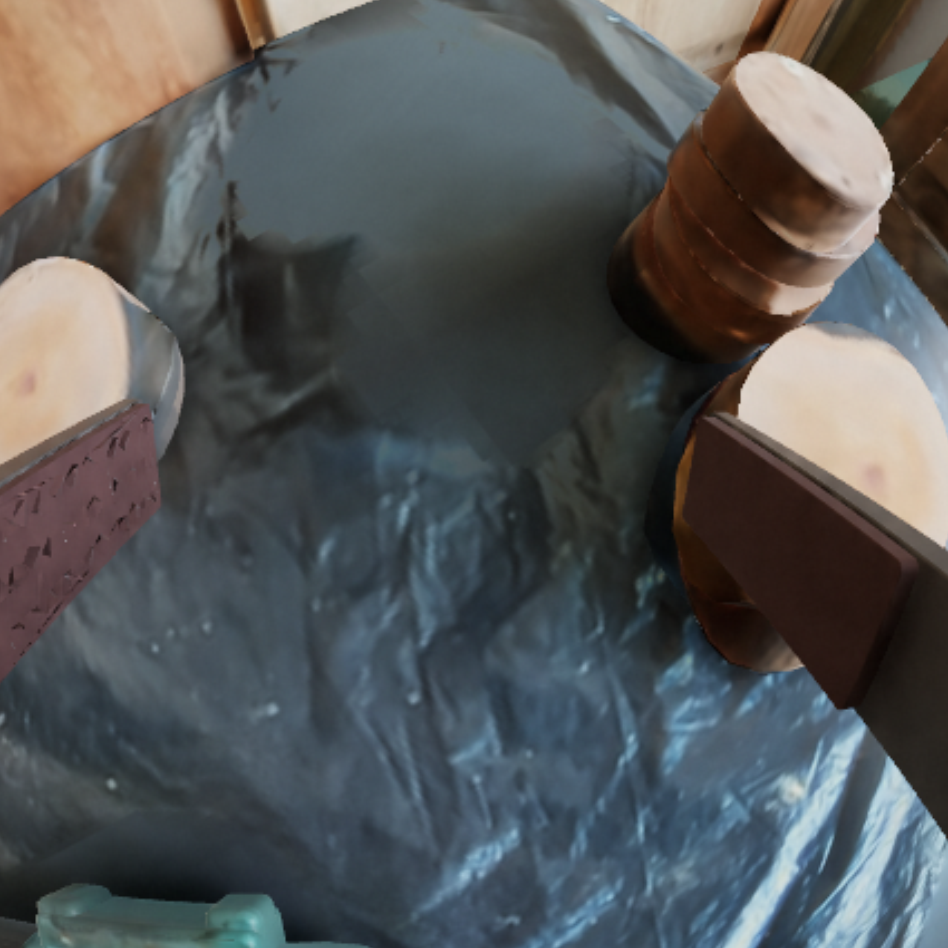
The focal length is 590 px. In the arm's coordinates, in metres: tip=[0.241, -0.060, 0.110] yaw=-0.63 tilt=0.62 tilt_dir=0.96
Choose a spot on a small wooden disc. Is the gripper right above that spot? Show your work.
Small wooden disc: at (768, 302)
Going straight down, the gripper lands at: (425, 524)
Gap right in the image ~ 0.090 m
Gap up in the image ~ 0.053 m
Image right, in the arm's axes = (cos(yaw), sin(yaw)) = (cos(-0.63), sin(-0.63)) = (0.808, -0.589)
Image up, in the arm's axes = (-sin(yaw), cos(yaw)) = (0.589, 0.808)
Move = gap right * image right + gap up * image up = 0.090 * (0.808, -0.589) + 0.053 * (0.589, 0.808) = (0.104, -0.010) m
New position = tip + move = (0.241, -0.060) + (0.104, -0.010) = (0.345, -0.070) m
Length of the move = sqrt(0.104**2 + (-0.010)**2) = 0.104 m
Lined up (within 0.02 m)? 0.104 >= 0.02, so no
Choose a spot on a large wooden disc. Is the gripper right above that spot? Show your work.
Large wooden disc: at (741, 625)
Going straight down, the gripper lands at: (425, 524)
Gap right in the image ~ 0.081 m
Gap up in the image ~ -0.029 m
Image right, in the arm's axes = (cos(yaw), sin(yaw)) = (cos(-0.63), sin(-0.63)) = (0.808, -0.589)
Image up, in the arm's axes = (-sin(yaw), cos(yaw)) = (0.589, 0.808)
Move = gap right * image right + gap up * image up = 0.081 * (0.808, -0.589) + (-0.029) * (0.589, 0.808) = (0.048, -0.071) m
New position = tip + move = (0.241, -0.060) + (0.048, -0.071) = (0.289, -0.131) m
Length of the move = sqrt(0.048**2 + (-0.071)**2) = 0.086 m
Lined up (within 0.02 m)? 0.086 >= 0.02, so no
